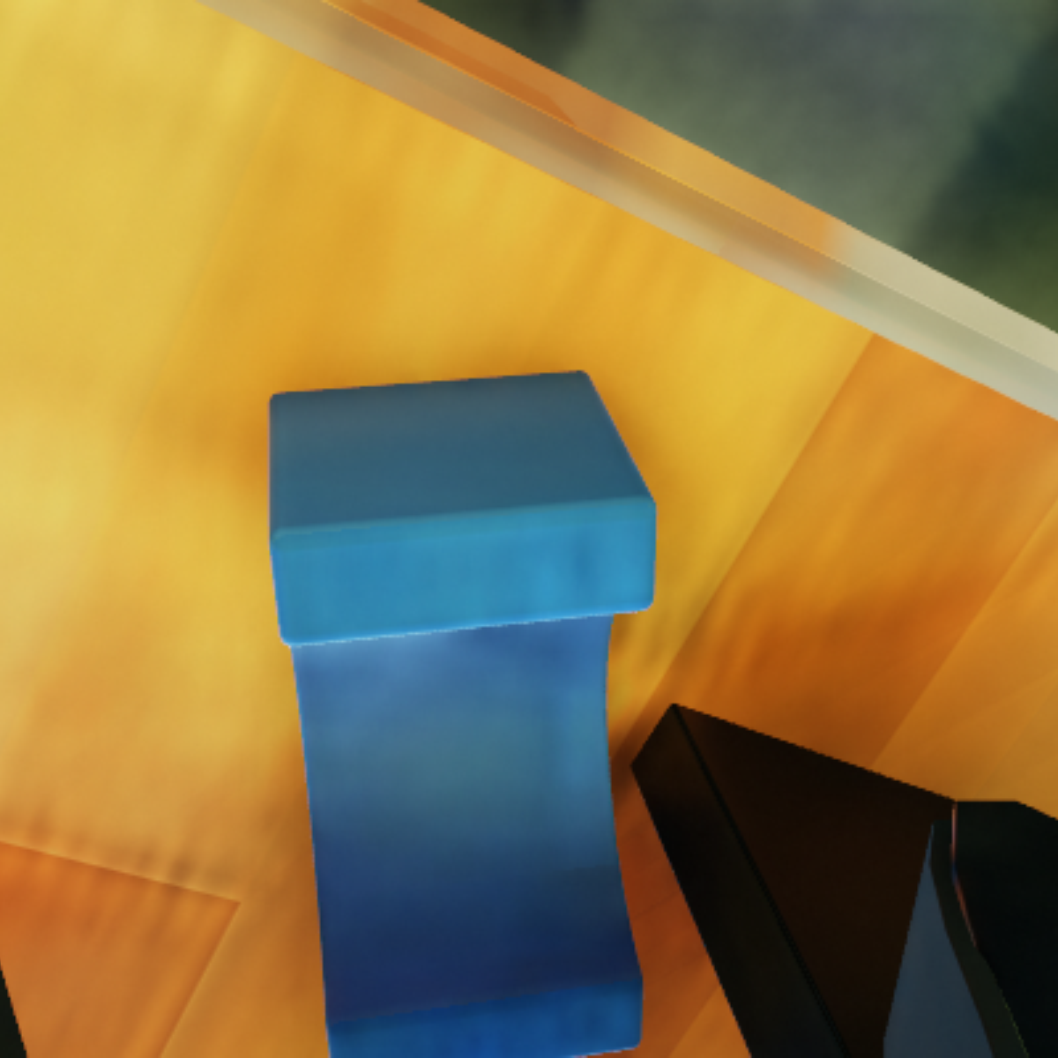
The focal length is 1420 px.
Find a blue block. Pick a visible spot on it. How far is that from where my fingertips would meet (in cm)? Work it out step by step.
Where the fingertips would meet: at (453, 947), depth ≈ 8.5 cm
Blue block: at (456, 776), depth ≈ 13.8 cm
Forward = object depth − fingertip depth = 13.8 − 8.5 = 5.3 cm
Right of the fingertips ≈ -0.4 cm
Down from the fingertips ≈ -0.1 cm
Distance = √(forward² + right² + down²) = √(5.3² + (-0.4)² + (-0.1)²) = 5.3 cm
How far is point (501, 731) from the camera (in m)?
0.138
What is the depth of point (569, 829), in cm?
14.0
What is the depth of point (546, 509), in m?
0.108
